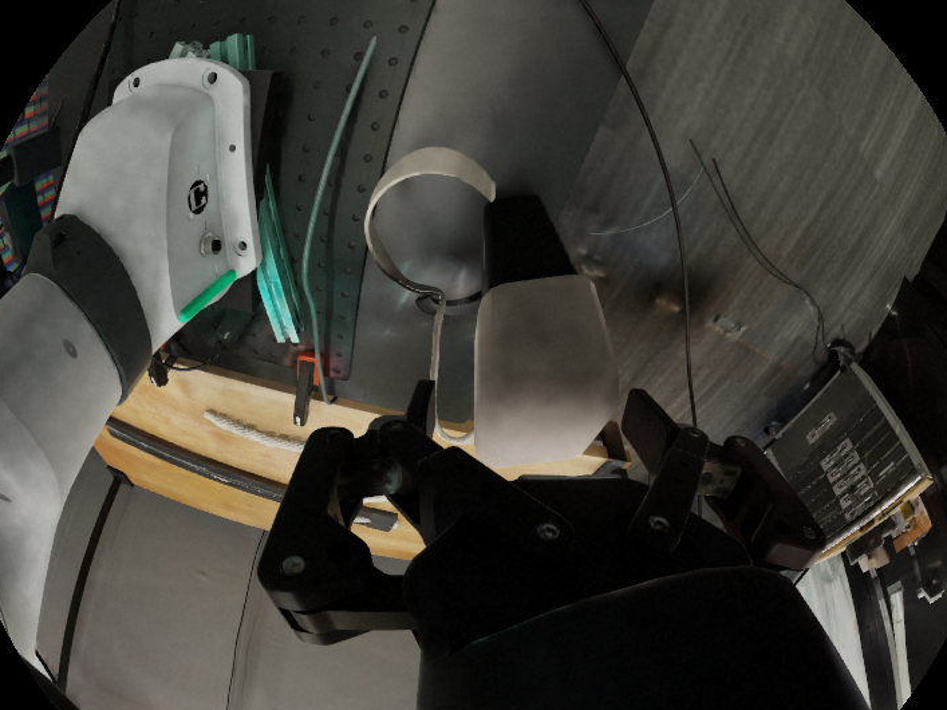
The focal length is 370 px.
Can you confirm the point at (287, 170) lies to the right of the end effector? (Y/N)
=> N
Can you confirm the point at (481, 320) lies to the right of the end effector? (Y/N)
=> N
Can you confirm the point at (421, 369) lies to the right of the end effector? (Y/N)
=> N
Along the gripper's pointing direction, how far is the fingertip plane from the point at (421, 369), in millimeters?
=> 215 mm
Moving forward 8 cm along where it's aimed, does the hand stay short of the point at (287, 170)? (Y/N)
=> Y
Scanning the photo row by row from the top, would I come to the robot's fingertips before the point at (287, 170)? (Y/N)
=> N
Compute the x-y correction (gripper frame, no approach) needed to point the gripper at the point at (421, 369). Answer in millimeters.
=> 82 mm left, 77 mm down
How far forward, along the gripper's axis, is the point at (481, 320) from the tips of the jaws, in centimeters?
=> 0.7 cm
